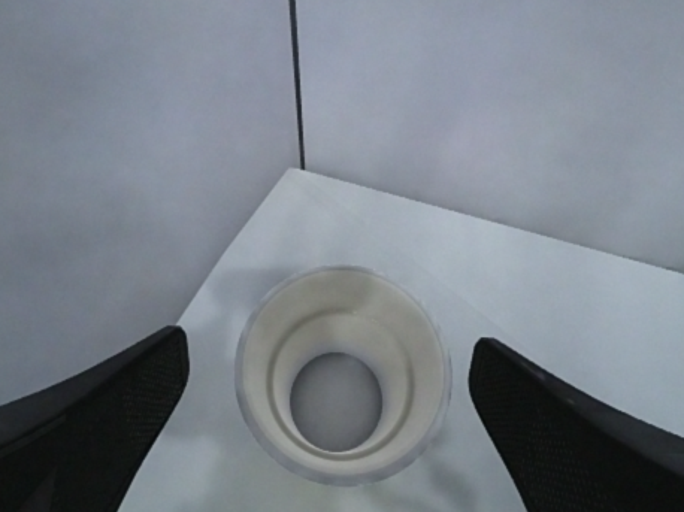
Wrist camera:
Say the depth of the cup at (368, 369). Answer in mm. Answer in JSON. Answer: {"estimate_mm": 182}
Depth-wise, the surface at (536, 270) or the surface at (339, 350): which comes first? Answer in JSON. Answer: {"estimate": "surface at (339, 350)"}
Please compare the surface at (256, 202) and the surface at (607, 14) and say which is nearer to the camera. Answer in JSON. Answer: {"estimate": "surface at (607, 14)"}
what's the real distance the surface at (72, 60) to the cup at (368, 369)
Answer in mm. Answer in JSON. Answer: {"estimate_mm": 180}
